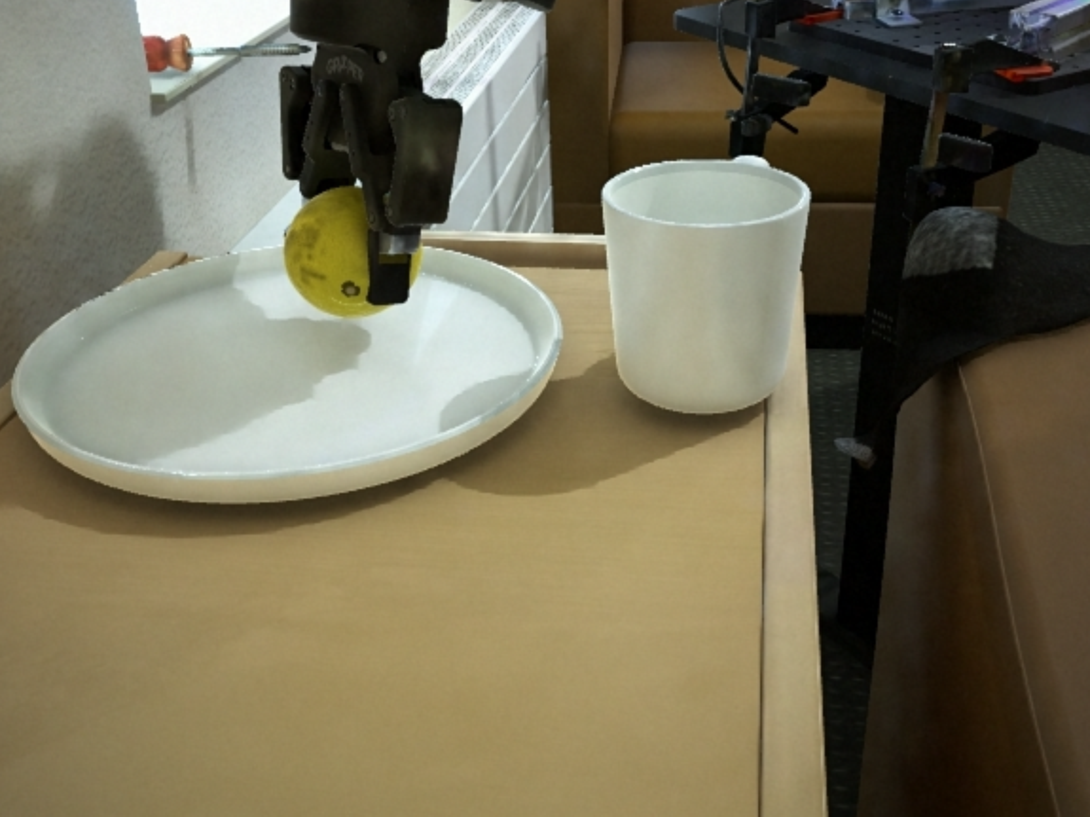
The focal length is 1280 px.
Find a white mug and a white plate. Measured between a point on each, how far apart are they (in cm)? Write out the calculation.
White mug: at (734, 258), depth ≈ 54.1 cm
White plate: at (251, 370), depth ≈ 63.4 cm
Gap in the image plane ≈ 22.9 cm
Depth gap = 63.4 - 54.1 = 9.3 cm
Straight-line distance = √(gap in the image plane² + depth gap²) = √(22.9² + 9.3²) = 24.7 cm
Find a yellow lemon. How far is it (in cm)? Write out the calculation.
Pixel: (336, 285)
Edge pixels: (315, 197), (346, 318)
Size in the image = √((346 - 315)² + (318 - 197)²) = 125 px
Real size ≈ 6.1 cm
Distance = focal length × real size / size in the image = 1280 × 6.1 / 125 = 62.5 cm
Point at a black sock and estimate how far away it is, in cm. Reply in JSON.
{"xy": [1015, 279], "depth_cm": 72.9}
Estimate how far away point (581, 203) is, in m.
2.175
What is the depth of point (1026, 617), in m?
0.515
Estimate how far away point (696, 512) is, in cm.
52.2
